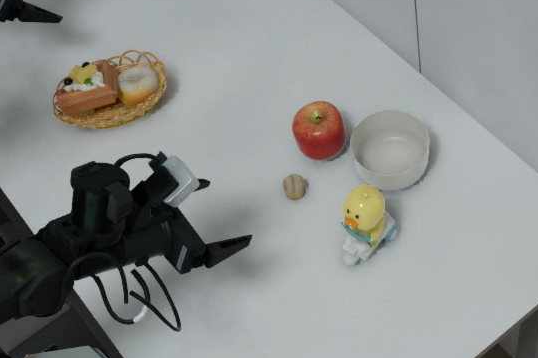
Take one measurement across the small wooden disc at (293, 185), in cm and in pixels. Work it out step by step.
Actual size ≈ 3.7 cm
Edge pixels: (291, 175), (297, 199)
Size in the image = √((297 − 291)² + (199 − 175)²) = 25 px
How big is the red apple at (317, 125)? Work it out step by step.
Actual size ≈ 8.4 cm
Edge pixels: (310, 103), (328, 158)
Size in the image = √((328 − 310)² + (158 − 103)²) = 58 px
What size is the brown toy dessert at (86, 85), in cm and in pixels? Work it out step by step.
Actual size ≈ 9.1 cm
Edge pixels: (58, 94), (116, 77)
Size in the image = √((116 − 58)² + (94 − 77)²) = 60 px
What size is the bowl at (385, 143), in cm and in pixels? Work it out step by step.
Actual size ≈ 11.7 cm
Edge pixels: (390, 110), (390, 190)
Size in the image = 190 − 110 = 80 px
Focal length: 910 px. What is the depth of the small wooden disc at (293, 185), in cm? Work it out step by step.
Distance from the camera = focal length × actual size / size in the image = 910 × 3.7 / 25 = 134.7 cm
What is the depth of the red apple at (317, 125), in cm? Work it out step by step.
Distance from the camera = focal length × actual size / size in the image = 910 × 8.4 / 58 = 131.8 cm
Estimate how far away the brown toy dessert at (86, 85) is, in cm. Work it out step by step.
Distance from the camera = focal length × actual size / size in the image = 910 × 9.1 / 60 = 138.0 cm
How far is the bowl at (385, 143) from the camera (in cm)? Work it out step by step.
Distance from the camera = focal length × actual size / size in the image = 910 × 11.7 / 80 = 133.1 cm
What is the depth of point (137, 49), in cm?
149.2
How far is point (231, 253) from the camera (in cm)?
107.5
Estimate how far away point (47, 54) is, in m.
1.513
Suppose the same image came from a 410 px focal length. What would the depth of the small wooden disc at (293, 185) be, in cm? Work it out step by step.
Distance from the camera = focal length × actual size / size in the image = 410 × 3.7 / 25 = 60.7 cm
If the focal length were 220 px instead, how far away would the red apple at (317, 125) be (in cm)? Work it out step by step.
Distance from the camera = focal length × actual size / size in the image = 220 × 8.4 / 58 = 31.9 cm
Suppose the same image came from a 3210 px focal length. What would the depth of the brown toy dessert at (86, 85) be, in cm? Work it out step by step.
Distance from the camera = focal length × actual size / size in the image = 3210 × 9.1 / 60 = 486.9 cm
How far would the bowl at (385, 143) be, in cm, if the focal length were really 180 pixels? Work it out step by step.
Distance from the camera = focal length × actual size / size in the image = 180 × 11.7 / 80 = 26.3 cm
